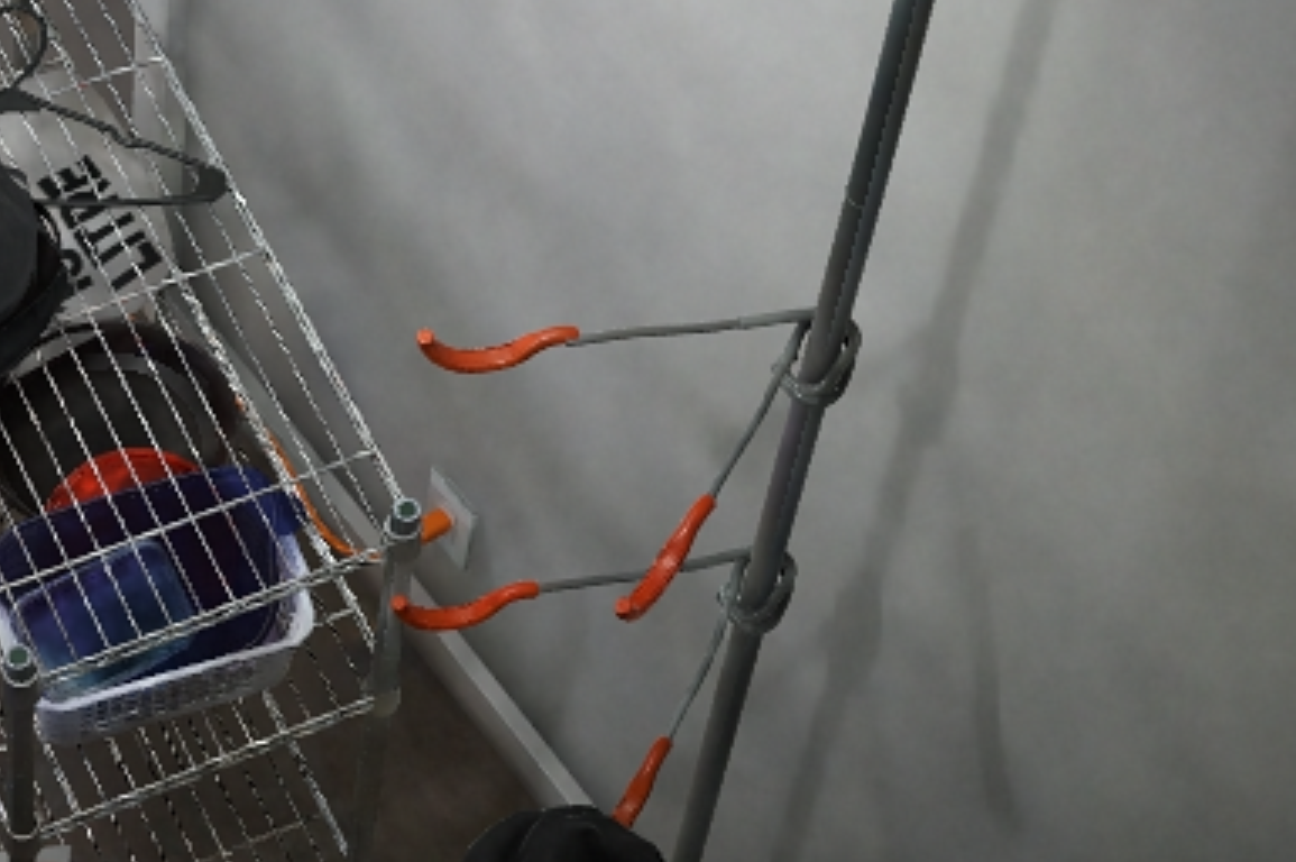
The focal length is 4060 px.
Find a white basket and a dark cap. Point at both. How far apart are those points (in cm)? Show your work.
White basket: at (52, 722), depth: about 377.7 cm
Dark cap: at (1, 345), depth: about 367.9 cm
Difference in the image plane: about 35.6 cm
Depth difference = 377.7 - 367.9 = 9.8 cm
Straight-line distance = sqrt(difference in the image plane^2 + depth difference^2) = sqrt(35.6^2 + 9.8^2) = 36.9 cm
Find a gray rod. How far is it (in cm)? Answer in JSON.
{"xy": [843, 267], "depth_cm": 312.5}
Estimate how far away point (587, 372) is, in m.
3.995
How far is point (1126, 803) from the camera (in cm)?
345.5
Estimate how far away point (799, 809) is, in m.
4.039
